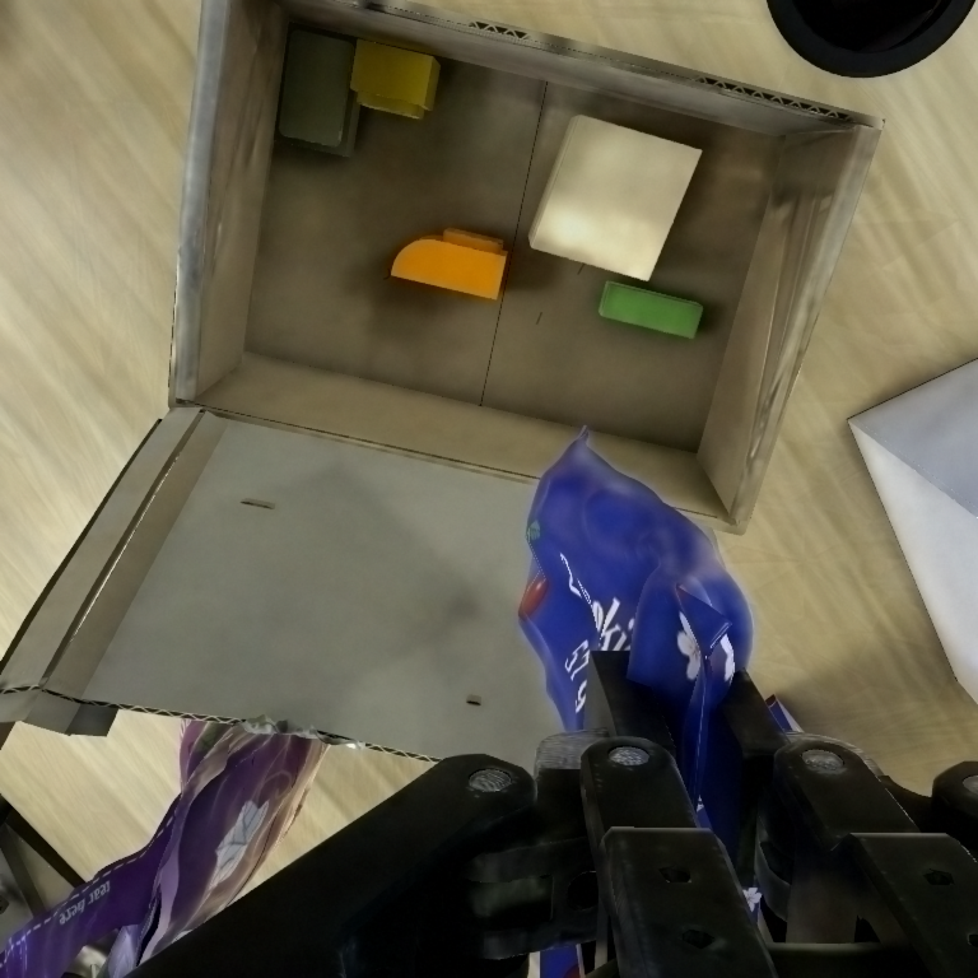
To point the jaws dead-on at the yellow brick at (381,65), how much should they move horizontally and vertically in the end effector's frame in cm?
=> left 7.7, up 15.1
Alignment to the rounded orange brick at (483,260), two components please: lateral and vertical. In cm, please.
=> left 3.5, up 7.3
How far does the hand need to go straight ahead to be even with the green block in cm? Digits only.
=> 28.7
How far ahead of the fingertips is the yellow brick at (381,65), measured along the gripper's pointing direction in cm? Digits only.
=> 26.6
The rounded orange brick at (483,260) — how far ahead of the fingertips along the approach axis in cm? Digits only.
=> 27.1
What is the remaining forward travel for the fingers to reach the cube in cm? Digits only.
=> 24.8
